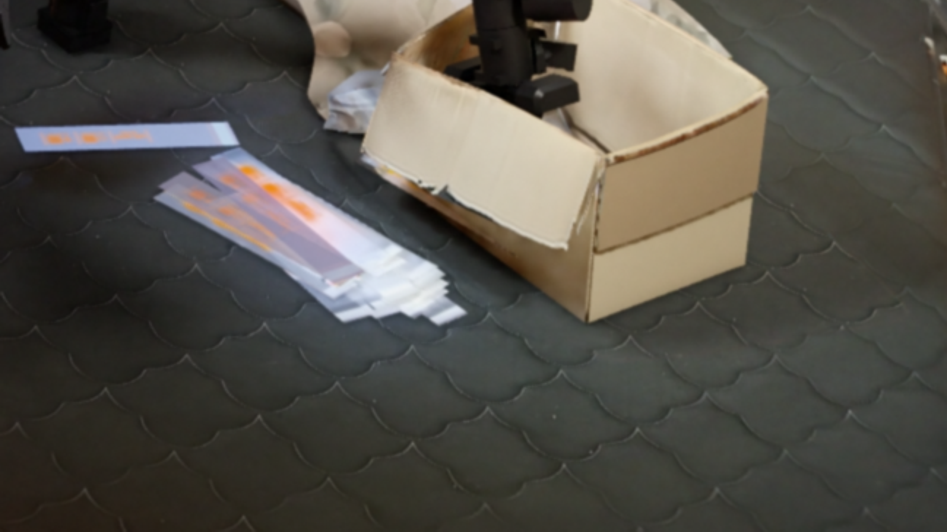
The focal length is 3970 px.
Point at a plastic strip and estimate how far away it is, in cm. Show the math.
Location: (139, 132)
Edge pixels: (20, 139), (233, 133)
Span in pixels = sqrt((233 - 20)^2 + (139 - 133)^2) = 213 px
Real span ≈ 24.5 cm
Distance from the camera = focal length * real span / span in pixels = 3970 * 24.5 / 213 = 456.6 cm
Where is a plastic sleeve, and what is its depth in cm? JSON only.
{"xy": [214, 198], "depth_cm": 431.5}
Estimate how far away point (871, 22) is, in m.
4.988
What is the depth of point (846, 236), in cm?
453.9
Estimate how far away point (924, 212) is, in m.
4.618
